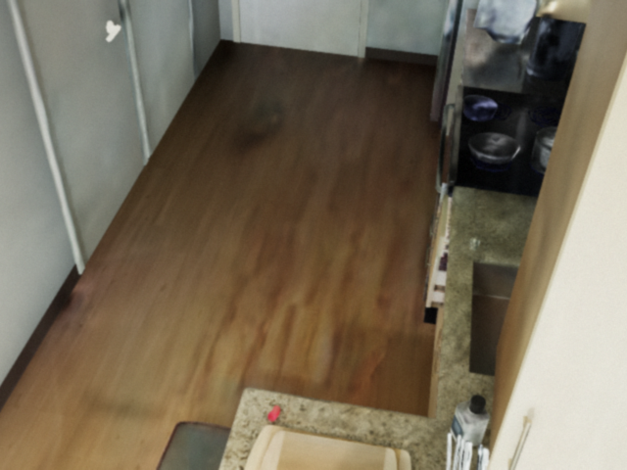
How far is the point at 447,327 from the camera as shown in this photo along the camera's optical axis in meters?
2.423

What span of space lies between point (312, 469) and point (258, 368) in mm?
1379

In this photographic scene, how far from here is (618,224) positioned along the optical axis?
3.148 feet

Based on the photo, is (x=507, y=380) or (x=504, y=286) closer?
(x=507, y=380)

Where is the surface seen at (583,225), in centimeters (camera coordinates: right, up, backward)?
(35.5, 1.2, -97.1)

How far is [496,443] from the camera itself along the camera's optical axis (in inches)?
52.84

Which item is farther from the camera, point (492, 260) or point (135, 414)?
point (135, 414)

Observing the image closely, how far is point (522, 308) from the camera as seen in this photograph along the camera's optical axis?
51.73 inches

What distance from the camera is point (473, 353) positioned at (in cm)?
257.8

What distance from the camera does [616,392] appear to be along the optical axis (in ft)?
3.857

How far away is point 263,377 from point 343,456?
1.328m

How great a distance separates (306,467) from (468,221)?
121.9cm

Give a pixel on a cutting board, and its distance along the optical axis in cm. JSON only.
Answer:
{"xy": [255, 460], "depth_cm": 203.2}

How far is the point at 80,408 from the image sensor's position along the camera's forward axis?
10.430 ft

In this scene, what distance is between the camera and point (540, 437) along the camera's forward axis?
1290mm

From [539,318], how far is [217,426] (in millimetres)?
1488

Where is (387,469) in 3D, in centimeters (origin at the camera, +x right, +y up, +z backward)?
(19.9, -63.2, -200.3)

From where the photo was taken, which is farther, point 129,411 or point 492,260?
point 129,411
